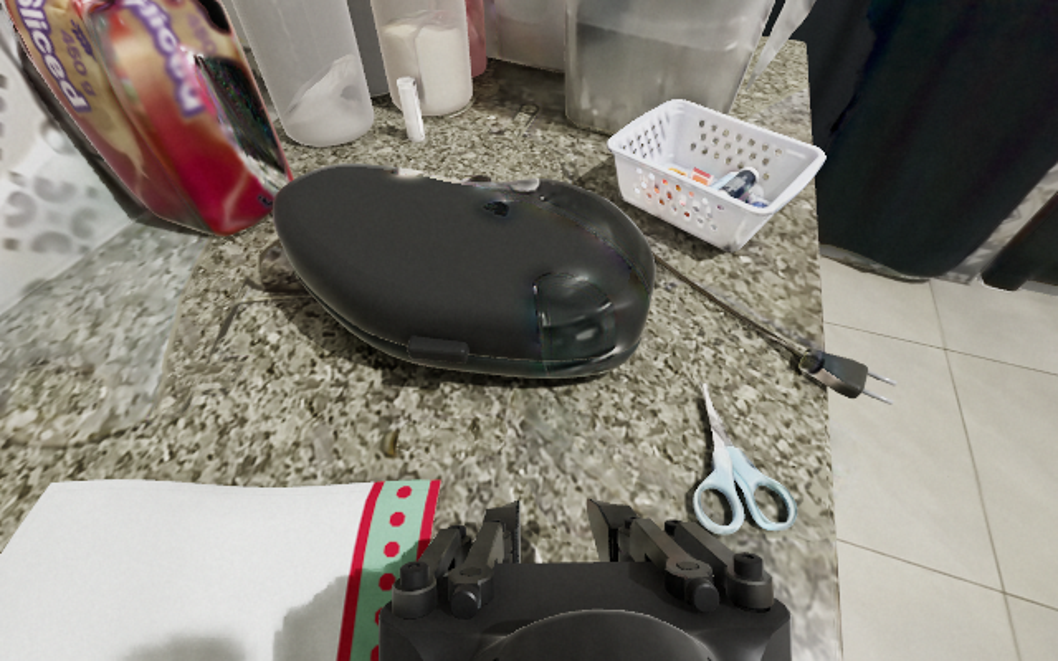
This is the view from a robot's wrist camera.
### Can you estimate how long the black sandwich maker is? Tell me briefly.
Estimated 23 cm.

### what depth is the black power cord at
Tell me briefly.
Around 31 cm.

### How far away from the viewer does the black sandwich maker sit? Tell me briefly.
Close to 27 cm.

